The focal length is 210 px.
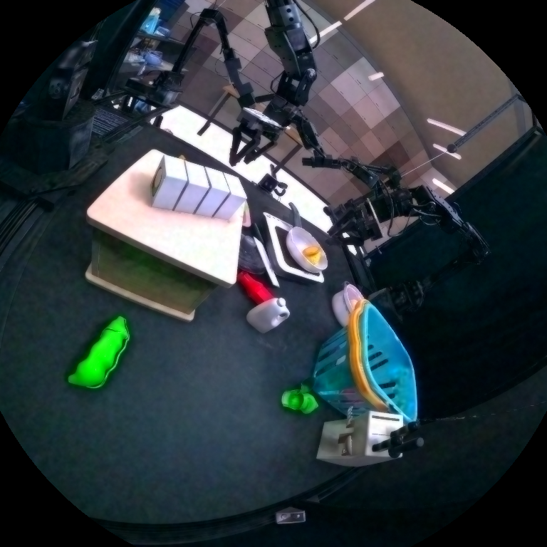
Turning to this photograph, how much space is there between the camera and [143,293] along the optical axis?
0.682ft

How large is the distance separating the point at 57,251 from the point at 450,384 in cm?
98.7

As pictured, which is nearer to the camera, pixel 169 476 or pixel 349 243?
pixel 169 476

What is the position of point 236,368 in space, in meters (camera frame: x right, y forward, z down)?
(-0.049, 0.262, 0.128)

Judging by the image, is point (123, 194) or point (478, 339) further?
point (478, 339)

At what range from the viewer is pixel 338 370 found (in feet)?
0.930

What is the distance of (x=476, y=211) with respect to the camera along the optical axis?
0.542 m

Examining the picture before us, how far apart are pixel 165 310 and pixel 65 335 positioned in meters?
0.127

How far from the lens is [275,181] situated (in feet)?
1.961

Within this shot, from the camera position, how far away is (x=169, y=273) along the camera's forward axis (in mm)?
184

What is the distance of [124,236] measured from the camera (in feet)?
0.448

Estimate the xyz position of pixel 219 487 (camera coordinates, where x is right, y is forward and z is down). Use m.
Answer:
(-0.062, 0.146, 0.245)

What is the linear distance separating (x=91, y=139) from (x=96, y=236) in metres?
0.282

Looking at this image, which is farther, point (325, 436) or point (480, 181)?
point (480, 181)

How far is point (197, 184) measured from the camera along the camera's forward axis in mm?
168

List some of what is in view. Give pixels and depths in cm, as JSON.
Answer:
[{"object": "black handle", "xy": [393, 453], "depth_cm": 17.4}, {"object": "white block", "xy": [216, 180], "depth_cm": 18.8}, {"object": "green toy vegetable", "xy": [111, 338], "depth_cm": 15.0}]

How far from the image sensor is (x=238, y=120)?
0.900 ft

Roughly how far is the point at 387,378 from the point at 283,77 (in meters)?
0.660
